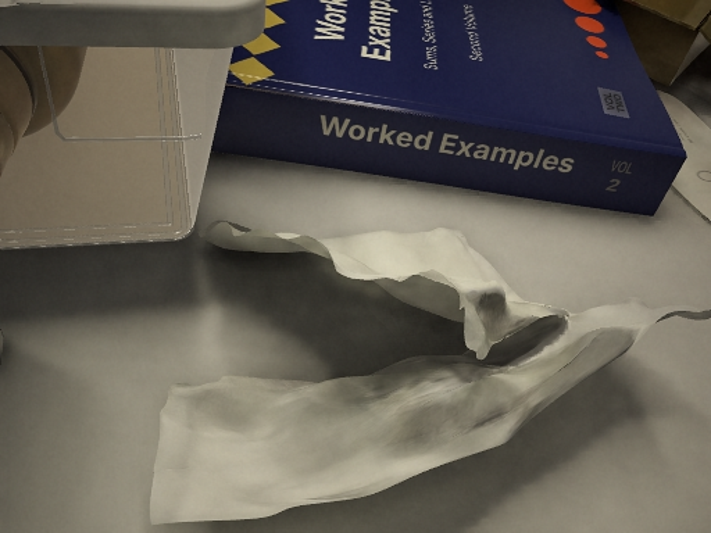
- For this image, is the crumpled napkin near x=429, y=424 less than 48cm away from the camera?
- yes
- Which one is more in the foreground, the spot at x=320, y=176 or the crumpled napkins near x=464, y=296?
- the crumpled napkins near x=464, y=296
- The crumpled napkins near x=464, y=296 to the crumpled napkin near x=429, y=424, how far?
- 4cm
- How far does the spot at x=447, y=274 sit from the spot at x=120, y=430?
- 15cm
- Can you measure the spot at x=342, y=85 to the spot at x=238, y=263?
- 10cm
- What's the distance from my viewpoint to the spot at x=120, y=430?
- 24cm
